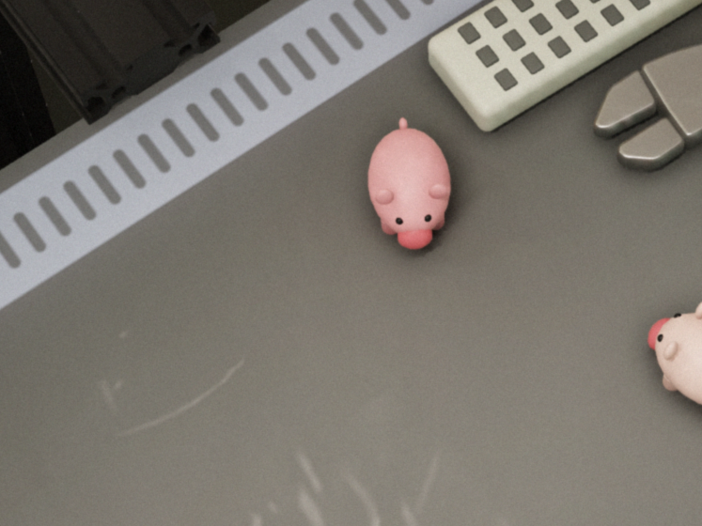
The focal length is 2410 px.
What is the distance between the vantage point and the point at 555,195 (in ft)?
2.911

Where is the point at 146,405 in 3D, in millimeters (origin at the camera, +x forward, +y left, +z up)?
(861, 73, -51)

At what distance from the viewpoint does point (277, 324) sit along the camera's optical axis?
87.1 cm

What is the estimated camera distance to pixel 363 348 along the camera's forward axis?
86.6 cm

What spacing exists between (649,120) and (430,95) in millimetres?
82

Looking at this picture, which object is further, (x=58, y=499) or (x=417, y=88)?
(x=417, y=88)

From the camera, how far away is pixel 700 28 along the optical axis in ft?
2.998

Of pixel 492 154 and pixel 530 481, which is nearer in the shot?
pixel 530 481

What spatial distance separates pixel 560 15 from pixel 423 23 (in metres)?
0.055

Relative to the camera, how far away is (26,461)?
854 millimetres

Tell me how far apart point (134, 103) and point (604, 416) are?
21.5cm

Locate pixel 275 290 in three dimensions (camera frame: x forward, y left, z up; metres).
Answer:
(0.877, 0.027, -0.010)

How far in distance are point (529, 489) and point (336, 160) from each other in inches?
5.81

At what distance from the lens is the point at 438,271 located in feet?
2.877

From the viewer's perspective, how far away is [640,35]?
2.969 feet

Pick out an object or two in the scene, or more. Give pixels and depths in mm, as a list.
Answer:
- adjustable wrench [663, 84]: 890 mm
- pink toy pig [396, 168]: 862 mm

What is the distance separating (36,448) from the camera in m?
0.856

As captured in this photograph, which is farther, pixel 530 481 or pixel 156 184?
pixel 156 184
